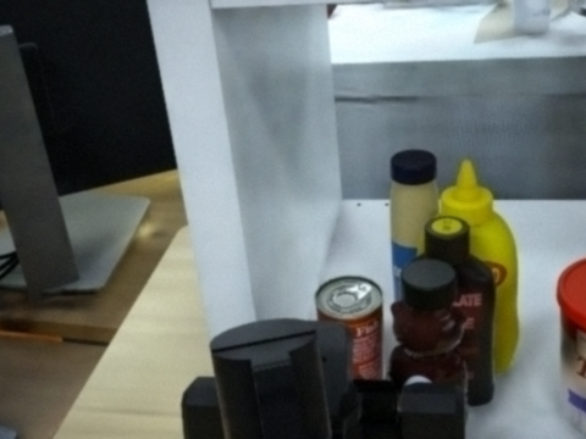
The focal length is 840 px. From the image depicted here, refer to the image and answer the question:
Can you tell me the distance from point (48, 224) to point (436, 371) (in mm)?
639

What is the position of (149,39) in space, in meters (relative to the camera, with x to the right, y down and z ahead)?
(-0.189, -0.238, 1.114)

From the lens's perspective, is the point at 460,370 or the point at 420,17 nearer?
the point at 460,370

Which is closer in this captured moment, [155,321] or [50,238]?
[155,321]

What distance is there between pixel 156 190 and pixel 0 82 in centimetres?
42.3

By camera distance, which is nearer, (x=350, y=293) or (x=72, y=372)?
(x=350, y=293)

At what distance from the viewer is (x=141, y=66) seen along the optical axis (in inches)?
44.32

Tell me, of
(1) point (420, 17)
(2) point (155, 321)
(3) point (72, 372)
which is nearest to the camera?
(2) point (155, 321)

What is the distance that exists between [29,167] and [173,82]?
57.4 cm

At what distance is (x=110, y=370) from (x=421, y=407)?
380 millimetres

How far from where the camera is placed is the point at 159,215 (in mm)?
1290

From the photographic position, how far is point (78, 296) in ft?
3.651

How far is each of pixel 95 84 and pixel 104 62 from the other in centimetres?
3.2

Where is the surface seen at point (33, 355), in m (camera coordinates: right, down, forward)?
(-0.326, 0.171, 1.063)

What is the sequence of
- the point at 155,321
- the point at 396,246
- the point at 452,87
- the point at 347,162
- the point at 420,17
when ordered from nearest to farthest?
the point at 396,246
the point at 155,321
the point at 452,87
the point at 347,162
the point at 420,17

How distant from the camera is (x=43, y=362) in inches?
41.26

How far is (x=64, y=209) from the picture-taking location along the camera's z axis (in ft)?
4.286

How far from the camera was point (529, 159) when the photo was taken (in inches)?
43.93

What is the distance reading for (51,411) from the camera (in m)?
0.967

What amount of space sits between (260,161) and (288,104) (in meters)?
0.107

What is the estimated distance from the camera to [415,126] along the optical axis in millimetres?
1134

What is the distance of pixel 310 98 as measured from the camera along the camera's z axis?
78.5 cm

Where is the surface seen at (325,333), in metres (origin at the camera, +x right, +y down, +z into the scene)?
(0.020, 0.070, 0.513)
